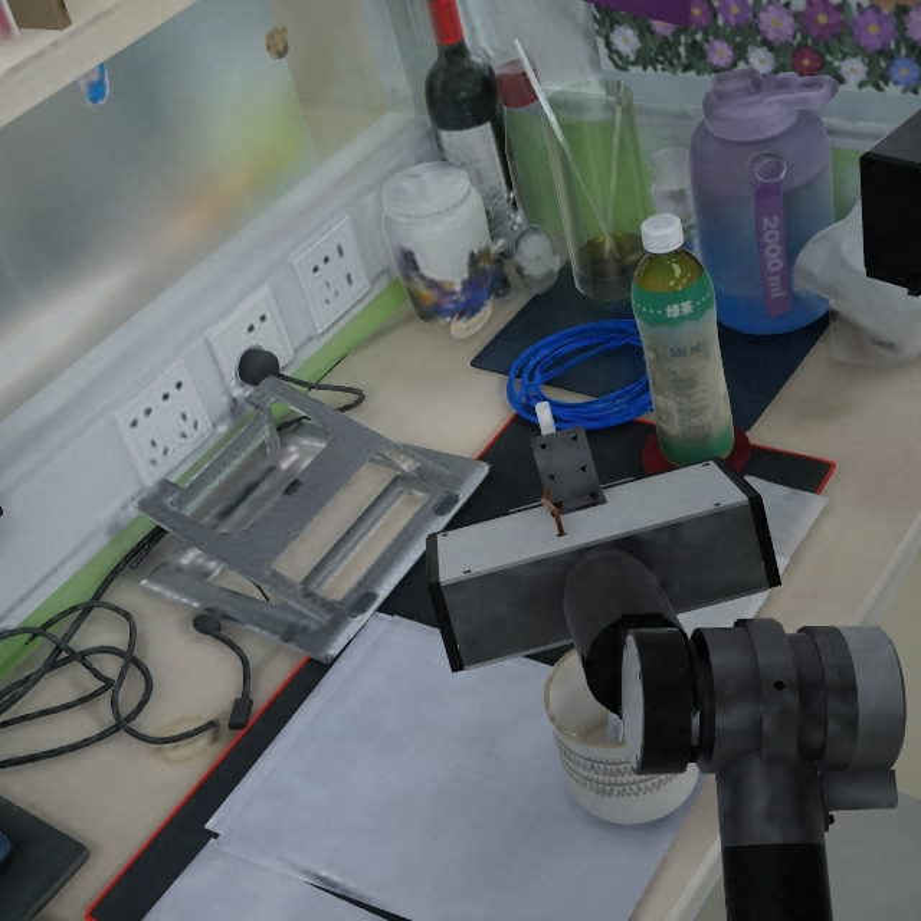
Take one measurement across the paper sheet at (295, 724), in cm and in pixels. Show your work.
True span ≈ 20.6 cm
Endpoints: (211, 831), (384, 614)
Span in the image = √((384 − 211)² + (831 − 614)²) = 278 px
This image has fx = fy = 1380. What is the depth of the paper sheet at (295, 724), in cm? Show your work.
Distance from the camera = focal length × true span ÷ span in the image = 1380 × 20.6 ÷ 278 = 102.3 cm
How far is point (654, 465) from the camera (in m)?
1.101
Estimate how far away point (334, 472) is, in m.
1.127
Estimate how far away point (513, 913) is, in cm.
82.2
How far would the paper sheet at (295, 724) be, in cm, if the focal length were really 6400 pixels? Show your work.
Distance from the camera = focal length × true span ÷ span in the image = 6400 × 20.6 ÷ 278 = 474.2 cm
